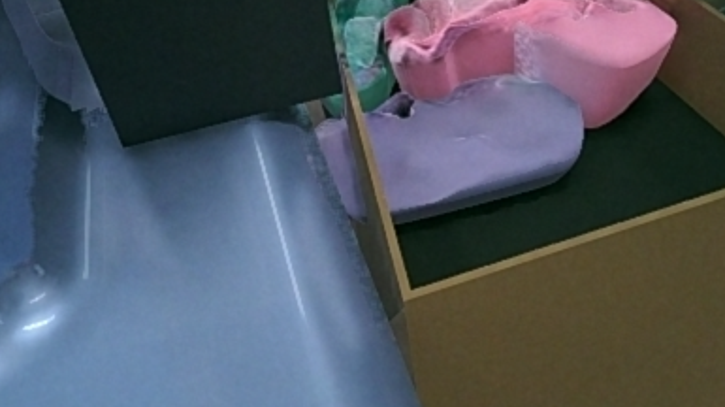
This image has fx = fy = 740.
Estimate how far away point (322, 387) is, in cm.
30.9
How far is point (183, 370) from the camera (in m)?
0.328
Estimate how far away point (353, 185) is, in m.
0.512
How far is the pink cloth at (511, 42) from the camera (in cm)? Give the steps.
Actual span ≈ 19.7 cm
Edge pixels: (386, 21), (658, 67)
Apparent span = √((658 − 386)² + (67 − 21)²) = 276 px
Distance = focal length × actual span / apparent span = 740 × 19.7 / 276 = 52.8 cm
